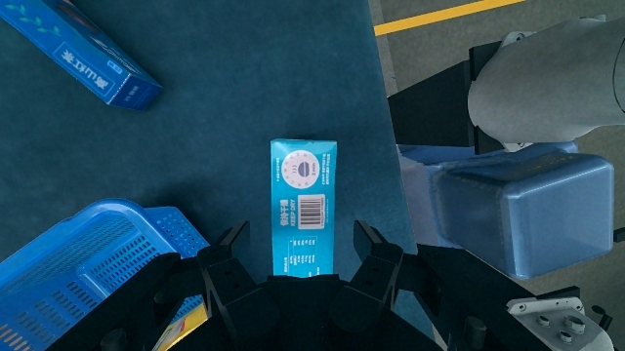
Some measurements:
In the gripper frame, the vertical correction needed to align with pixel (19, 296) is 133 mm down.
Of the light blue box at (305, 209) and the long blue box at (71, 45), the one the claw is nearest to is the light blue box.
Along where the gripper points, the separation between its tips and the blue basket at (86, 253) is 133 mm.
Pixel (325, 206) lies roughly 27 mm from the fingertips.
Lining up the fingers on the blue basket means moving them 315 mm to the left and 91 mm down.
